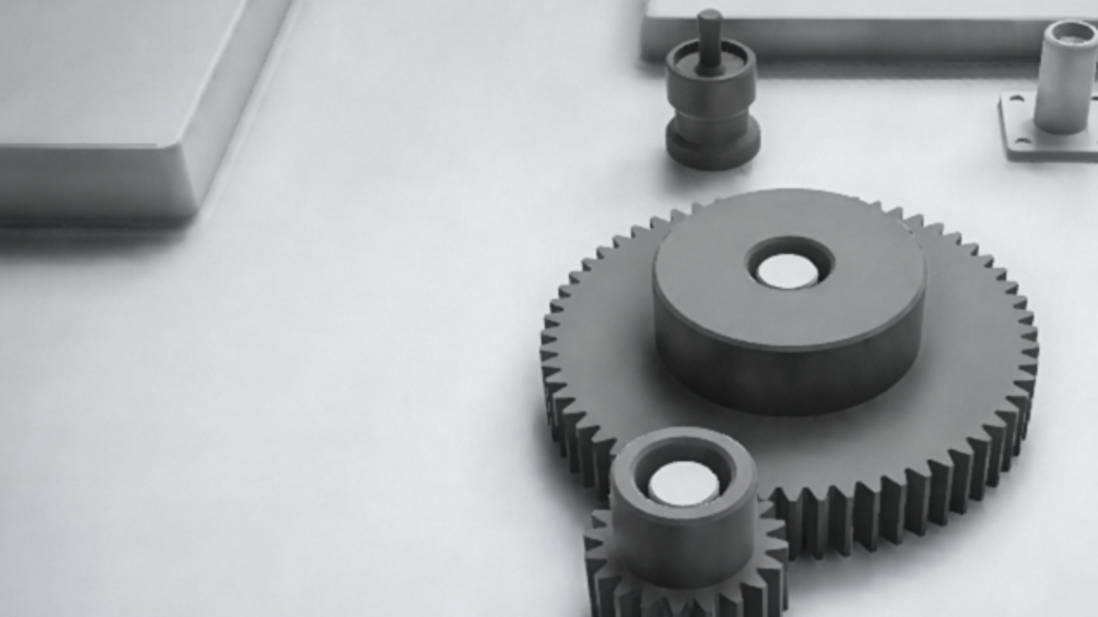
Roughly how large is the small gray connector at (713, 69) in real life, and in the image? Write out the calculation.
Real size ≈ 2.4 cm
Opposite edges: (713, 9), (713, 171)
Size in pixels = 171 − 9 = 162 px
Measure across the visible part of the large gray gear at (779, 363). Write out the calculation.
Real size ≈ 6.3 cm
Opposite edges: (558, 294), (1025, 440)
Size in pixels = √((1025 − 558)² + (440 − 294)²) = 489 px
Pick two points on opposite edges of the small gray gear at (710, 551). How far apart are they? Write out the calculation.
Real size ≈ 2.3 cm
Opposite edges: (584, 551), (788, 551)
Size in pixels = 788 − 584 = 204 px
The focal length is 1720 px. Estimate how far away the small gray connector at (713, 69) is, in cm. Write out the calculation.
Depth = focal length × real size / size in pixels = 1720 × 2.4 / 162 = 25.5 cm
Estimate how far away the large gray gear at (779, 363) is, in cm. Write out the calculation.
Depth = focal length × real size / size in pixels = 1720 × 6.3 / 489 = 22.2 cm
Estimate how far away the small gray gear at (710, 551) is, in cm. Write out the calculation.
Depth = focal length × real size / size in pixels = 1720 × 2.3 / 204 = 19.4 cm
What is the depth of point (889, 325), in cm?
20.2
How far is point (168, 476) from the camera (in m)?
0.216
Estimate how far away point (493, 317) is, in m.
0.238
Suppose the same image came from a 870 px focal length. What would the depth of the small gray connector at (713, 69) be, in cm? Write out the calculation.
Depth = focal length × real size / size in pixels = 870 × 2.4 / 162 = 12.9 cm
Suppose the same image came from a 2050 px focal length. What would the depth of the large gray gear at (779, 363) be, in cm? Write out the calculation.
Depth = focal length × real size / size in pixels = 2050 × 6.3 / 489 = 26.4 cm
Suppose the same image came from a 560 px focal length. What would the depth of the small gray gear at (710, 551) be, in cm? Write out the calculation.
Depth = focal length × real size / size in pixels = 560 × 2.3 / 204 = 6.3 cm
